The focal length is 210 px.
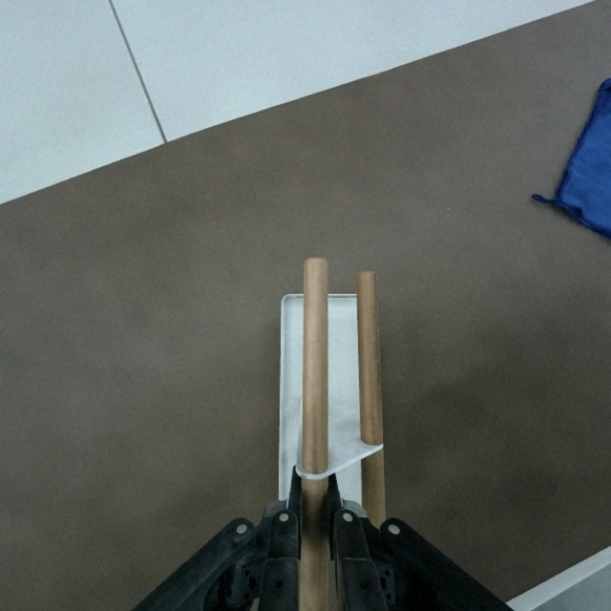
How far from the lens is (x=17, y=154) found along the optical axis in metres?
0.353

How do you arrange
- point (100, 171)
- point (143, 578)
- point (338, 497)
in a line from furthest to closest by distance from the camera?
point (100, 171) > point (143, 578) > point (338, 497)

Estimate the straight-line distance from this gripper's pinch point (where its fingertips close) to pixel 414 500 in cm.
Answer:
25.6

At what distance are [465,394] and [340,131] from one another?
46.6 cm

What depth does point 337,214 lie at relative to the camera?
0.341 meters

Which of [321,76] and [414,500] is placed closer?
[414,500]

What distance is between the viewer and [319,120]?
0.362 metres

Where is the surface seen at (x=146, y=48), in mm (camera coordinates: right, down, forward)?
(-288, -467, 381)

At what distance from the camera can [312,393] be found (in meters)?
0.117

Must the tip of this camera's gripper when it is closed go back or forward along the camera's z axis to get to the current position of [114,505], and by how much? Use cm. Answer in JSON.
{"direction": "forward", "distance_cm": 14.2}

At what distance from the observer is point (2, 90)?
0.369 meters

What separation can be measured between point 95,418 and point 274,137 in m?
0.507

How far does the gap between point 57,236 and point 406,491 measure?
0.643 metres

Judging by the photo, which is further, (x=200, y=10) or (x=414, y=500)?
(x=200, y=10)

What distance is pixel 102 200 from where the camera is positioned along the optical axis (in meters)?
0.339

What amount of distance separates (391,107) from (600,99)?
1.199 ft

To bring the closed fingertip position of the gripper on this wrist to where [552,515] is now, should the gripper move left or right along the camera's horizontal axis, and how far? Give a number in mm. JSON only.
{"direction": "right", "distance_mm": 331}

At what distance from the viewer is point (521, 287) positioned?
329mm

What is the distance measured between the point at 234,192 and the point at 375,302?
1.021ft

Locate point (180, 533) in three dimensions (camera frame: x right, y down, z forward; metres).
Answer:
(-0.163, 0.298, 0.275)

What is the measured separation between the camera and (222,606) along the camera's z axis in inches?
3.21

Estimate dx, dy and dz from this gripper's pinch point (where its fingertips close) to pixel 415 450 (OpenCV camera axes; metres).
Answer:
(0.150, 0.088, 0.158)

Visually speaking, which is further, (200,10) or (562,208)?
(200,10)

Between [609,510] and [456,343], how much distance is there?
0.968ft

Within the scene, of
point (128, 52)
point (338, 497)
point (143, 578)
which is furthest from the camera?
point (128, 52)

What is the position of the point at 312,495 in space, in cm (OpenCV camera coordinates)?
(0.4, 10.1, 11.1)

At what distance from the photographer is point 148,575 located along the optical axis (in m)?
0.268
